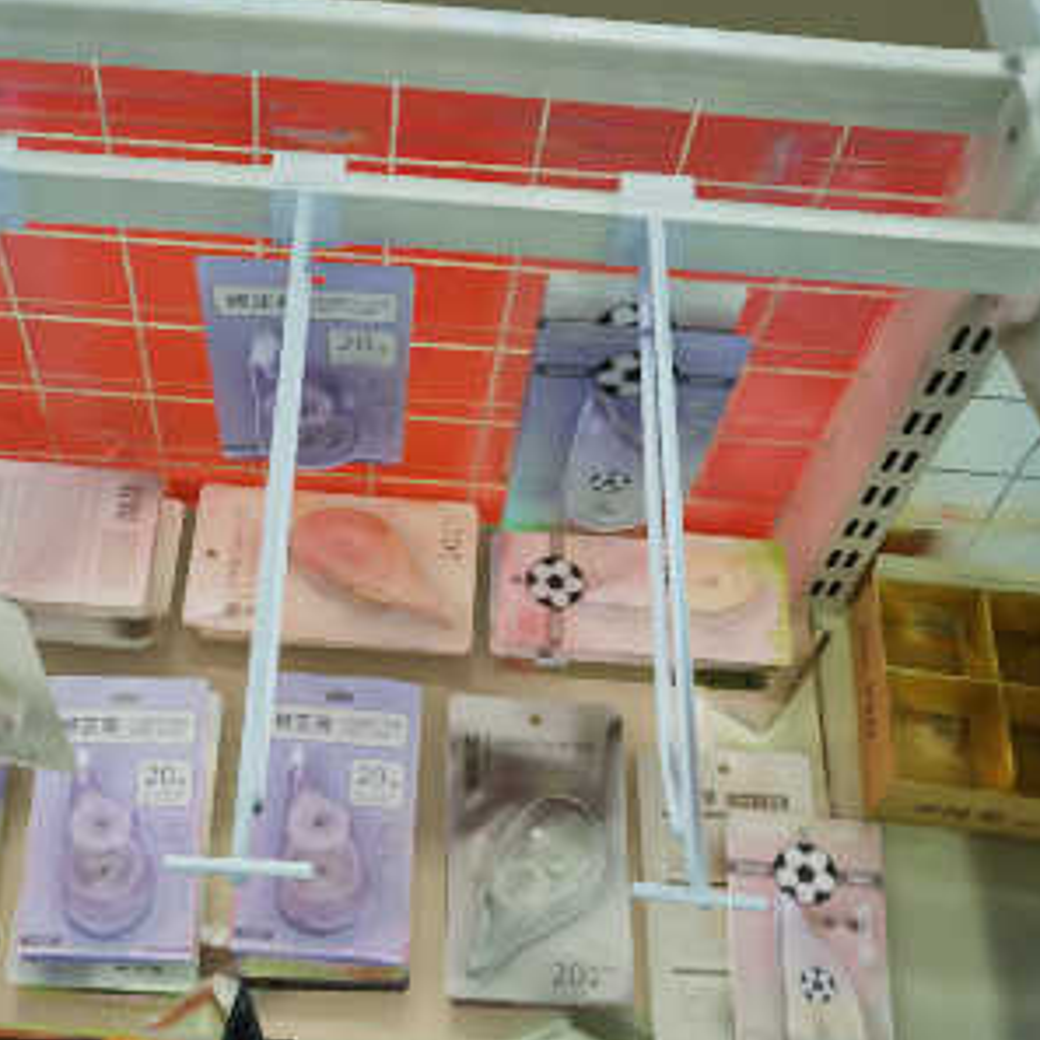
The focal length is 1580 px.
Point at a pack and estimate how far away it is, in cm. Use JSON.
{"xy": [677, 936], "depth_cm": 80.7}
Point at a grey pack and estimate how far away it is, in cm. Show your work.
Pixel: (530, 856)
Endpoints: (539, 701), (539, 1001)
Apparent size = 1001 - 701 = 300 px
Physical size ≈ 15.8 cm
Depth = focal length × physical size / apparent size = 1580 × 15.8 / 300 = 83.2 cm
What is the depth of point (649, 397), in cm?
59.6
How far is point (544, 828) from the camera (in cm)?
80.2
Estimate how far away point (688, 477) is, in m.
0.70
